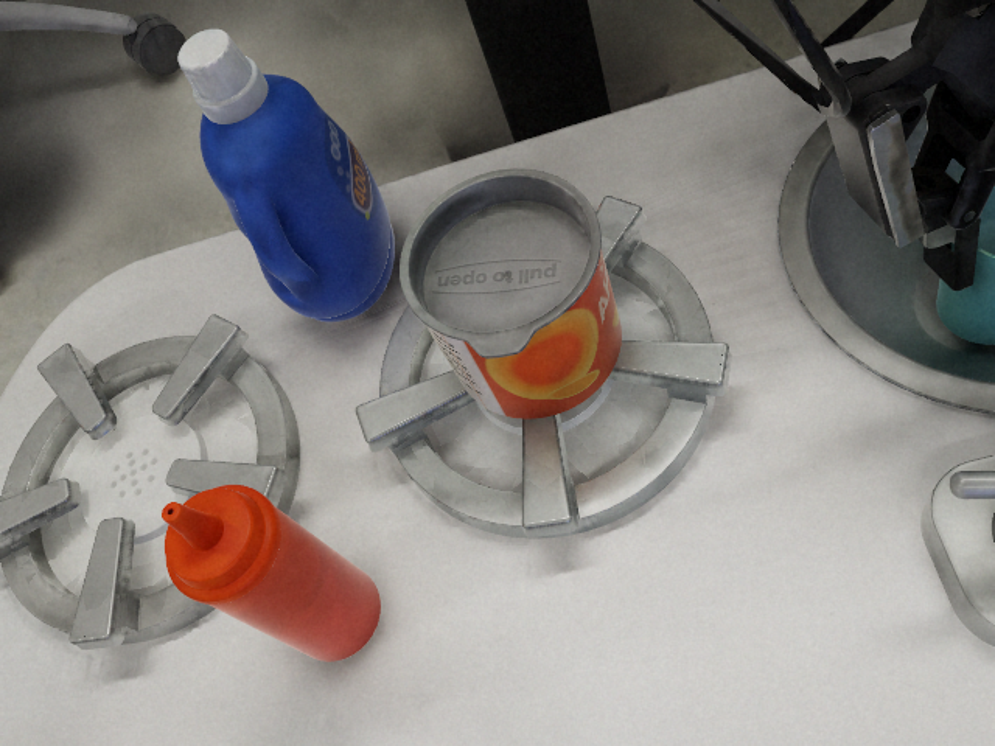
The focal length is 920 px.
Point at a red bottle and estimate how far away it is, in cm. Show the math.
Location: (305, 611)
Endpoints: (242, 623), (293, 519)
Span in the image = √((293 − 242)² + (623 − 519)²) = 116 px
Physical span ≈ 3.4 cm
Depth = focal length × physical span / span in the image = 920 × 3.4 / 116 = 27.0 cm
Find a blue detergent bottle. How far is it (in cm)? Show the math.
Location: (330, 198)
Endpoints: (241, 232), (366, 165)
Span in the image = √((366 − 241)² + (232 − 165)²) = 142 px
Physical span ≈ 5.9 cm
Depth = focal length × physical span / span in the image = 920 × 5.9 / 142 = 38.2 cm
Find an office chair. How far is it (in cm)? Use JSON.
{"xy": [160, 52], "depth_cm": 120.9}
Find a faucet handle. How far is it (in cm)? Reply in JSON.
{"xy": [978, 487], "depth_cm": 24.3}
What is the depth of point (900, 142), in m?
0.28
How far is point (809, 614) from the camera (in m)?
0.30
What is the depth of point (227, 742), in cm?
32.5
